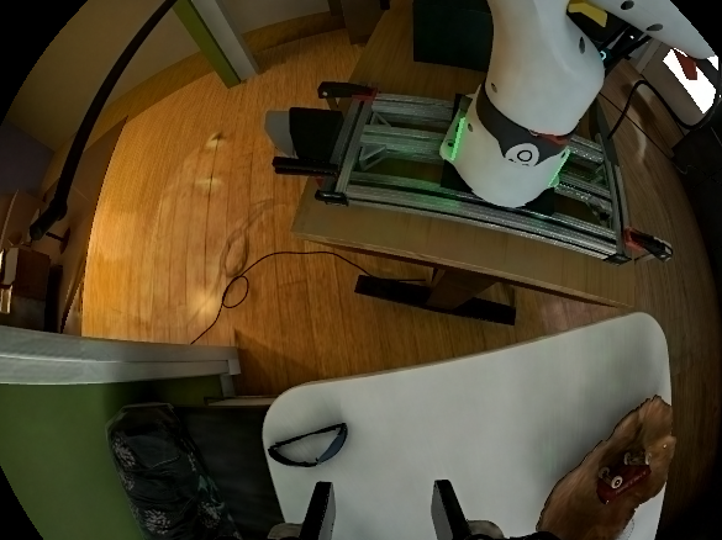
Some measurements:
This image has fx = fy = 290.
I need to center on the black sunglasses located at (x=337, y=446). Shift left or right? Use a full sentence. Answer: Horizontally, the black sunglasses located at (x=337, y=446) is offset from the gripper to the left.
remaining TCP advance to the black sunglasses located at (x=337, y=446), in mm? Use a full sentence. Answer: The axial distance from the jaws to the black sunglasses located at (x=337, y=446) is 256 millimeters.
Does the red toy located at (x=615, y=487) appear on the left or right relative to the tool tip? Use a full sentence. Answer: The lateral correction needed for the red toy located at (x=615, y=487) is to the right.
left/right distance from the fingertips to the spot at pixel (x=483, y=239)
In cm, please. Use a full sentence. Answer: The left-right offset of the spot at pixel (x=483, y=239) with respect to the end effector is 15.4 centimeters right.
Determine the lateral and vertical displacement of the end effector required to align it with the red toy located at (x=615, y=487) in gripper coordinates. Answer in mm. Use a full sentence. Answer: The sideways and vertical offset from the gripper's axis to the red toy located at (x=615, y=487) is 364 millimeters right and 207 millimeters down.
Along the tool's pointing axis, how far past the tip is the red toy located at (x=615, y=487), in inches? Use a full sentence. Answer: Along the gripper's pointing direction, the red toy located at (x=615, y=487) lies ahead of the fingertips by 6.1 inches.
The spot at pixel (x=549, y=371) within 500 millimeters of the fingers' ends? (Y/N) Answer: Y
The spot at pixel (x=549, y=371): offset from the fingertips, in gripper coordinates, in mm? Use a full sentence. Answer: Measured from the fingertips in the gripper frame, the spot at pixel (x=549, y=371) lies 256 millimeters right, 24 millimeters down and 262 millimeters forward.
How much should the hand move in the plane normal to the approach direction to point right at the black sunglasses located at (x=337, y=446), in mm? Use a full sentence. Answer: The sideways and vertical offset from the gripper's axis to the black sunglasses located at (x=337, y=446) is 61 millimeters left and 123 millimeters down.
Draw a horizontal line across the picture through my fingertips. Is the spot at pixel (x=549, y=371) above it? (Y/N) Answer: Y.
